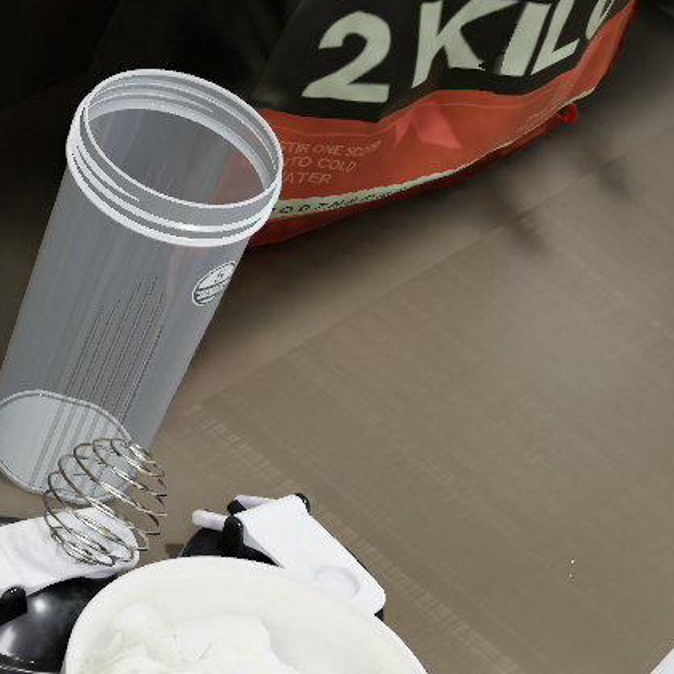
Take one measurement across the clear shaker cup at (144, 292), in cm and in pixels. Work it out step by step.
Physical size: about 8.0 cm
Endpoints: (35, 261), (214, 313)
Size in the image = sqrt((214 - 35)^2 + (313 - 261)^2) = 186 px
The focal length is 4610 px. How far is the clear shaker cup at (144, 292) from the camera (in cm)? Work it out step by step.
Depth = focal length * physical size / size in the image = 4610 * 8.0 / 186 = 198.3 cm
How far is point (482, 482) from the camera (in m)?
2.143
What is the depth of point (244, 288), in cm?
219.0
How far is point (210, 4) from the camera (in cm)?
215.8
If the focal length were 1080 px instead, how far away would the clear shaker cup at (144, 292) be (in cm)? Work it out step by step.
Depth = focal length * physical size / size in the image = 1080 * 8.0 / 186 = 46.5 cm
